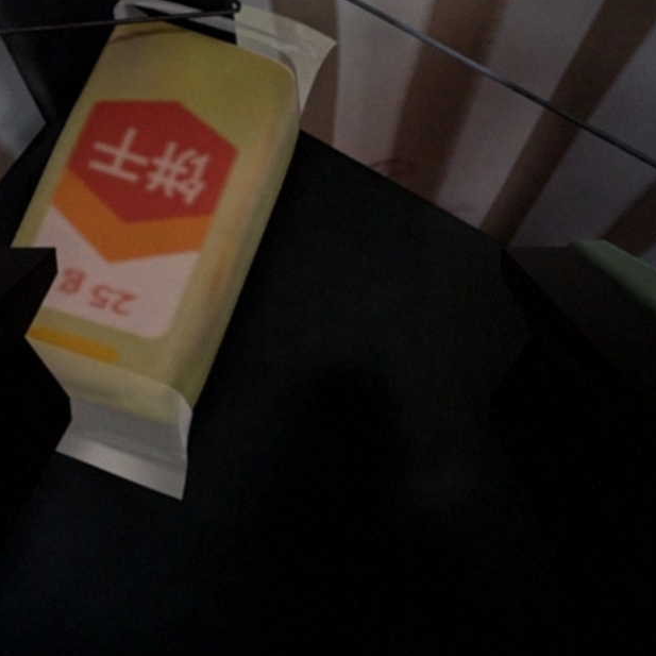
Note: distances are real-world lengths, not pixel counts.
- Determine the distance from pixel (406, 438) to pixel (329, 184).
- 2 inches
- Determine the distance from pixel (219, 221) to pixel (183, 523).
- 2 inches
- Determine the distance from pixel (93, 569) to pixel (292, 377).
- 2 inches
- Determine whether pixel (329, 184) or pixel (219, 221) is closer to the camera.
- pixel (219, 221)
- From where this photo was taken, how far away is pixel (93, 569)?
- 6 inches
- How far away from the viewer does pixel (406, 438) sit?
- 6 inches
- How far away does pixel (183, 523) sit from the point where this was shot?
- 6 inches
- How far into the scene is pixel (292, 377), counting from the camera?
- 6 inches
